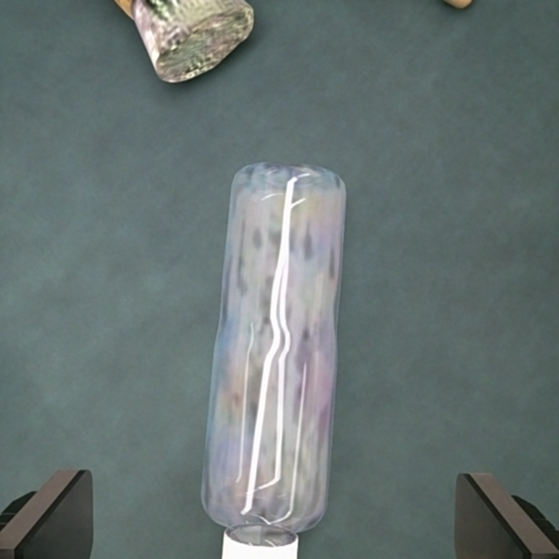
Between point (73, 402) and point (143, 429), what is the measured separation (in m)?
0.04

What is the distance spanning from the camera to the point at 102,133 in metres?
0.31

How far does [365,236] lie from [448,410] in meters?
0.10

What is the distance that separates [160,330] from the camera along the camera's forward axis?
11.84 inches

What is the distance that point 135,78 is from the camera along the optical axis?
312 millimetres

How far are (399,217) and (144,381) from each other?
6.16 inches

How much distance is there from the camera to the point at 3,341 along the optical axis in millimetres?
298

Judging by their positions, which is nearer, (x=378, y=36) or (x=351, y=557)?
(x=351, y=557)

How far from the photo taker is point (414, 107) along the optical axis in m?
0.32

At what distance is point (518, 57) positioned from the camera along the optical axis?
0.32m

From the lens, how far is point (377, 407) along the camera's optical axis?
301mm

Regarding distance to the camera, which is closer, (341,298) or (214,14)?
(214,14)

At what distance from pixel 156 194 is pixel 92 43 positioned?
0.09m

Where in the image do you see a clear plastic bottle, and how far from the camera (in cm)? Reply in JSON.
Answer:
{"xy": [246, 494], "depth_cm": 24.0}

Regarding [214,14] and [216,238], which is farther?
[216,238]

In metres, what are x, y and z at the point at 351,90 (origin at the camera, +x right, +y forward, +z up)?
(0.039, 0.315, 0.101)

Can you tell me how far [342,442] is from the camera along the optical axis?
29.9 centimetres

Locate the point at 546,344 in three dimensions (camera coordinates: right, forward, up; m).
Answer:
(0.139, 0.307, -0.034)
